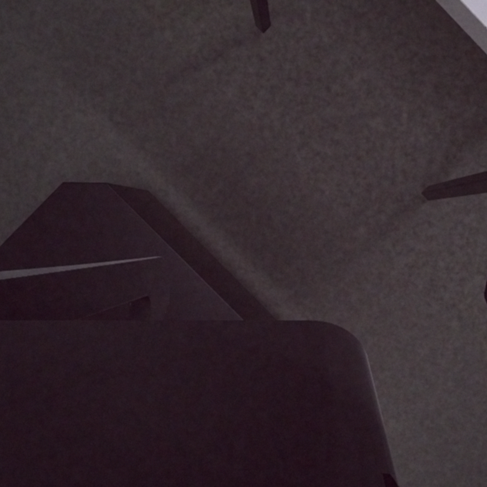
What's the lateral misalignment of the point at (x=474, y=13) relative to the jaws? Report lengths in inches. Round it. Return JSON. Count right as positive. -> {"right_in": 5}
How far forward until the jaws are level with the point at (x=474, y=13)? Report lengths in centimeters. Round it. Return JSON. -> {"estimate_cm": 23}
